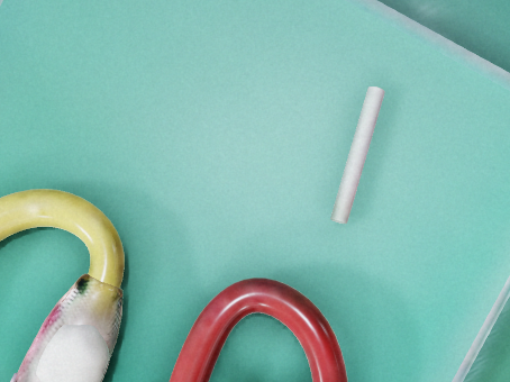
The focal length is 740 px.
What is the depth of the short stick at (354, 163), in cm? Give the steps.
Real size ≈ 3.8 cm
Opposite edges: (338, 222), (377, 87)
Size in the image = √((377 - 338)² + (222 - 87)²) = 141 px
Depth = focal length × real size / size in the image = 740 × 3.8 / 141 = 19.9 cm
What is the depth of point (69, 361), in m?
0.185
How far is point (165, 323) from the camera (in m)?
0.204
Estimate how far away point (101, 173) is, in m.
0.205
